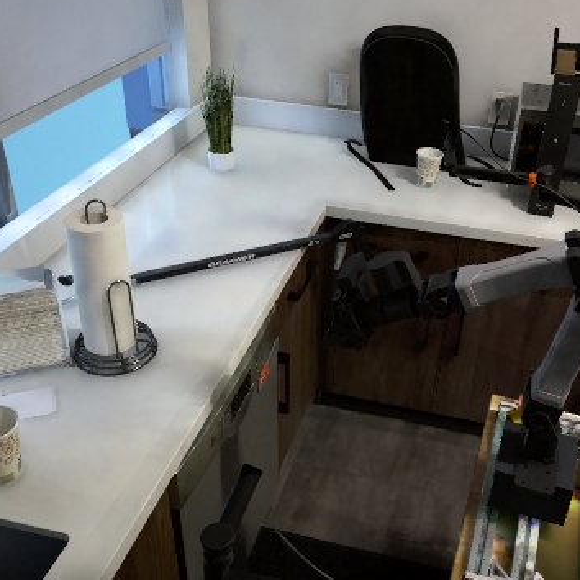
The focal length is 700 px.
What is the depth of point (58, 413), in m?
1.315
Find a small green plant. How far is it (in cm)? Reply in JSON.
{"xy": [218, 164], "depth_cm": 229.6}
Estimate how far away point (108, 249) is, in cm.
129.3
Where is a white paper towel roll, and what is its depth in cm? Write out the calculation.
Pixel: (99, 269)
Edges: (74, 285), (129, 276)
Span in pixels = sqrt((129 - 74)**2 + (285 - 276)**2) = 56 px
True span ~ 10.2 cm
Depth = focal length * true span / span in pixels = 700 * 10.2 / 56 = 127.5 cm
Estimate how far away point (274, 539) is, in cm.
212.2
